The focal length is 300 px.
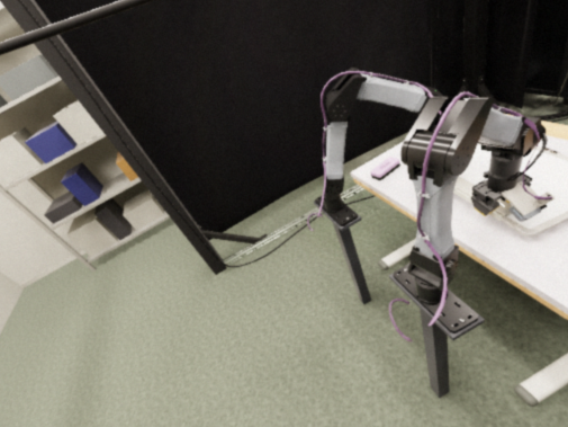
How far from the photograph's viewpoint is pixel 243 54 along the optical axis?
1559 mm

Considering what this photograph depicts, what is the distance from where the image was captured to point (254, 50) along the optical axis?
1566mm

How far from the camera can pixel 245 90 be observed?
1.655m

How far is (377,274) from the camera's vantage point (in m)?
1.545

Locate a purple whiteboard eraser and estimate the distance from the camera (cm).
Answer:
[378, 174], 113.0 cm

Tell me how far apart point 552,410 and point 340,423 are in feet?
2.178

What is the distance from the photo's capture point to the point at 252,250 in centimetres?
200.0

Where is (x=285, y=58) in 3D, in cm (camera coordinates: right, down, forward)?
(-0.3, -83.3, 163.3)

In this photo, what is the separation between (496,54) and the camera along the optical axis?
6.422 feet

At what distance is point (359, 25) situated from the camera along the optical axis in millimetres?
1691

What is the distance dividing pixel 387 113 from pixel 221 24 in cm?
119.1

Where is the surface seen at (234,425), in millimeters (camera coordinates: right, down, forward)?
(-215, 902, 1211)

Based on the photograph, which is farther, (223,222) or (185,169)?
(223,222)

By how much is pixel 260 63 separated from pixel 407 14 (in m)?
0.890

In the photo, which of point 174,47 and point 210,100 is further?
point 210,100

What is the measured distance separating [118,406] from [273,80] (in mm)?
1941

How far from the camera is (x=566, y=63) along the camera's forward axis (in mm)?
1887
